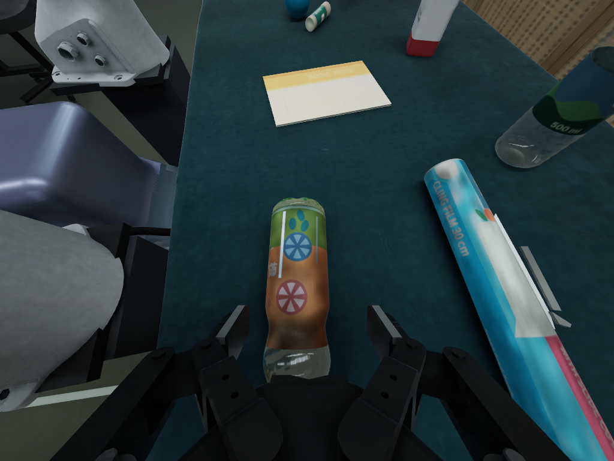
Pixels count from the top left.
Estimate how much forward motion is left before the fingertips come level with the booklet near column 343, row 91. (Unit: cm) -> roughly 25.7 centimetres
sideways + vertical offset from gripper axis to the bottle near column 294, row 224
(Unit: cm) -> 1.3 centimetres left / 6.2 centimetres up
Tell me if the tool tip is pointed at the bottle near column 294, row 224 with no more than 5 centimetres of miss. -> no
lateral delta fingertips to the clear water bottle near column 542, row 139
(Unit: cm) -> 29.7 centimetres right
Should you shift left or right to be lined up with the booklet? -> right
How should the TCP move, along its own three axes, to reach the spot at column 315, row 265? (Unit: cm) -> 0.7 centimetres right / 2.7 centimetres up / 3.4 centimetres forward
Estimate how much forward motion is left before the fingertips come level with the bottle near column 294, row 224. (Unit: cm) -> roughly 4.8 centimetres
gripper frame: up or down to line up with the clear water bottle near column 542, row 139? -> up
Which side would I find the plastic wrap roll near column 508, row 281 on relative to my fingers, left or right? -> right
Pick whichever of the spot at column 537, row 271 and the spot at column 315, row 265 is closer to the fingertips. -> the spot at column 315, row 265
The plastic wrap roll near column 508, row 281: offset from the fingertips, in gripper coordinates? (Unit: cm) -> 18.5 centimetres right / 1.1 centimetres up / 3.4 centimetres forward
